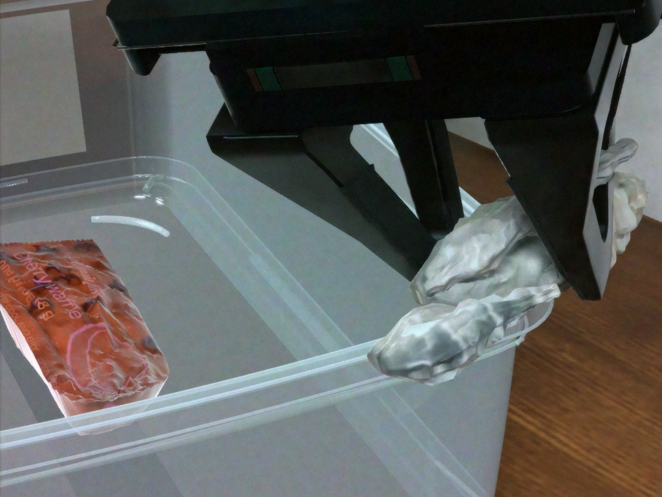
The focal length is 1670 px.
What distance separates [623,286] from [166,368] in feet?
0.599

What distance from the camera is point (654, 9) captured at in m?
0.274

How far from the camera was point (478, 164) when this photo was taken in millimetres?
722

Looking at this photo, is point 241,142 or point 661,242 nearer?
point 241,142

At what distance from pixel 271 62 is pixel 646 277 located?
1.172 ft

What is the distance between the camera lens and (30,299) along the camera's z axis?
56.4 centimetres

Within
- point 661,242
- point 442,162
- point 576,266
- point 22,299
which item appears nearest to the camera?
point 576,266

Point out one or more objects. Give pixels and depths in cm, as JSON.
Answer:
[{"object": "crumpled tissue", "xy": [494, 289], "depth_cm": 35.1}]

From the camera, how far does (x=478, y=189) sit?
2.294 ft

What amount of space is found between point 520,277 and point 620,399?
217 mm

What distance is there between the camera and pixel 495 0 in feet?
0.908

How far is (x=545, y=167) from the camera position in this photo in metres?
0.303

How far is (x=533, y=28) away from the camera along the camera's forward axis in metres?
0.285

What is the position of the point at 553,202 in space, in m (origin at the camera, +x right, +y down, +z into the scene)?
(0.042, -0.009, 0.316)

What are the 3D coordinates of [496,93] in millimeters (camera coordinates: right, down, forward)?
(29, -27, 289)

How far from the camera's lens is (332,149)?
0.322 m

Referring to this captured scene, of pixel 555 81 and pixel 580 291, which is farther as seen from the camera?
pixel 580 291

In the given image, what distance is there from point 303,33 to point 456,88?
2.9 centimetres
